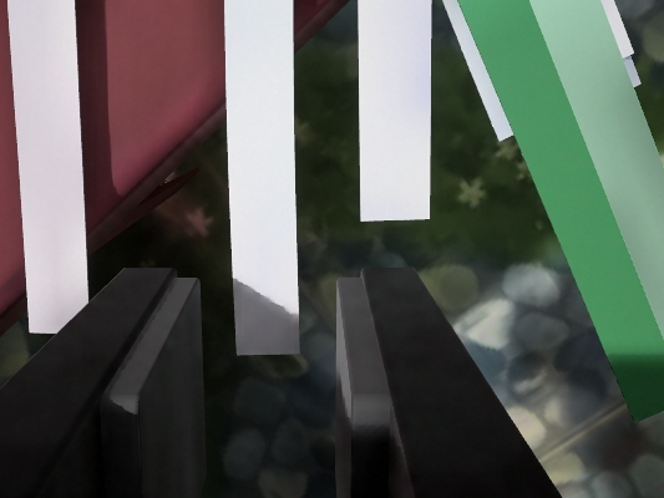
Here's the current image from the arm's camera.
What's the range from the camera to the straight white strip @ [274, 239]?
Answer: 10.3 cm.
Is the long white strip @ [41, 47] nearer than 4 cm to the camera or not? Answer yes or no.
Answer: No.
Work out how far the spot at pixel [401, 432] is from the camera's viewpoint.
Answer: 5.5 cm.
